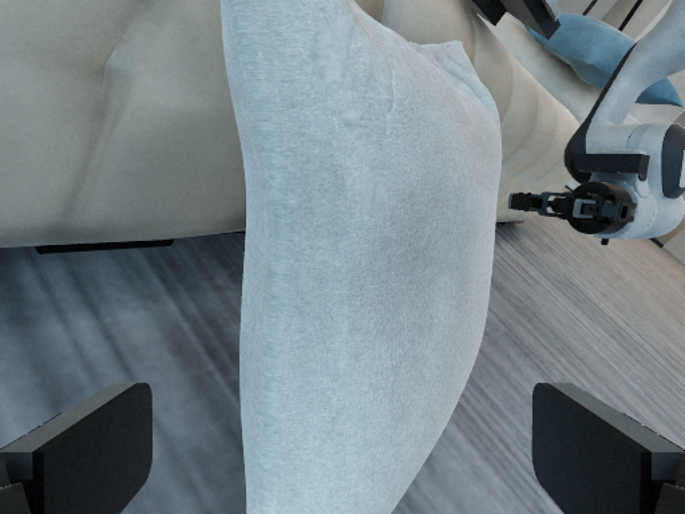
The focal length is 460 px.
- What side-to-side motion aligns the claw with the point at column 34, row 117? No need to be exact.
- 19 centimeters to the left
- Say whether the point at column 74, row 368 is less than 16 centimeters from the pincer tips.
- no
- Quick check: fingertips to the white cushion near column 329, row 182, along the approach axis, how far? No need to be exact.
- about 10 centimeters
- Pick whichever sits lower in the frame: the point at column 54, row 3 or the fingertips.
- the fingertips
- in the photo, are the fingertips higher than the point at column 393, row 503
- yes
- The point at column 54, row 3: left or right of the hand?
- left
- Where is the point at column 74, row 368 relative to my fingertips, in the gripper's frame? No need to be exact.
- 21 centimeters to the left / 6 centimeters down / 25 centimeters forward
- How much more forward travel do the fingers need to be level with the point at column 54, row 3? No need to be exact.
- about 14 centimeters
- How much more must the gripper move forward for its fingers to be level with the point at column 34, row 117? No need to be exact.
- about 17 centimeters
